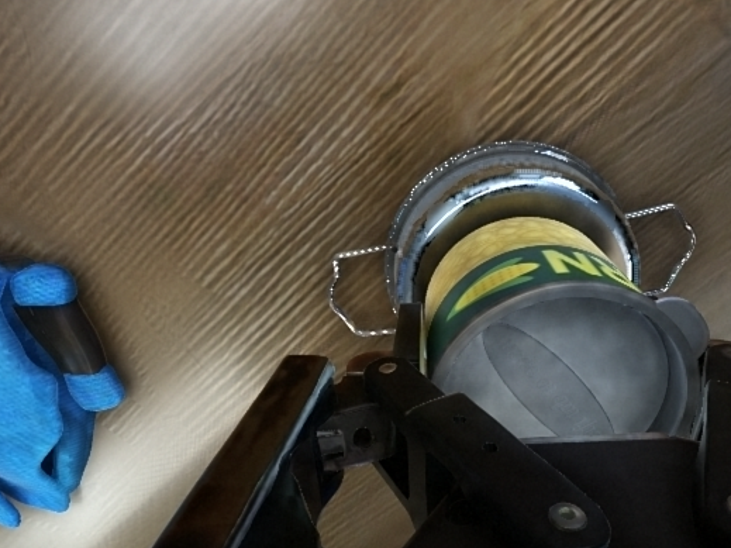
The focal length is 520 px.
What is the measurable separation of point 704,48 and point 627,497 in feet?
0.544

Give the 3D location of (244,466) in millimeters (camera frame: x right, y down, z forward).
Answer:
(-19, 31, 85)

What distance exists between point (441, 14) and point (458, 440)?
147mm

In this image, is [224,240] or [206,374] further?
[206,374]

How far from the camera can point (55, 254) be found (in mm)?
222

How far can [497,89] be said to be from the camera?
0.600 feet

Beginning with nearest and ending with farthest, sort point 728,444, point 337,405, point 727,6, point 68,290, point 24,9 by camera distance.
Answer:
point 728,444, point 337,405, point 727,6, point 24,9, point 68,290

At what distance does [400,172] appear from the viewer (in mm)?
197

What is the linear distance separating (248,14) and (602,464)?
173 mm

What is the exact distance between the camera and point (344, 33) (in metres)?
0.182

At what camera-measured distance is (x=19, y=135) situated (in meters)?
0.206

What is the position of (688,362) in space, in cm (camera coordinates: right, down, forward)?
(7.4, 2.0, 10.9)

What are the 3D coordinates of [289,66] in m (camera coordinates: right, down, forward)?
(-0.025, -0.070, 0.188)

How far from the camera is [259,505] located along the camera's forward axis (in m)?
0.082

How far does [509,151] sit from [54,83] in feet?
0.520

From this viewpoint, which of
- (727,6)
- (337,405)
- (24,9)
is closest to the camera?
(337,405)

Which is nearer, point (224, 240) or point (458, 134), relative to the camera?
point (458, 134)

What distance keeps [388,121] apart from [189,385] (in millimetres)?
142

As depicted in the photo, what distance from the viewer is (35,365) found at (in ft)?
0.710

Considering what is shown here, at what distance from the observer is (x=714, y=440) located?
77mm

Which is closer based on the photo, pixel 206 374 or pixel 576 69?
pixel 576 69

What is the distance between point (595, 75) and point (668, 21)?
2.8 centimetres

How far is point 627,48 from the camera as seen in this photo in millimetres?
174
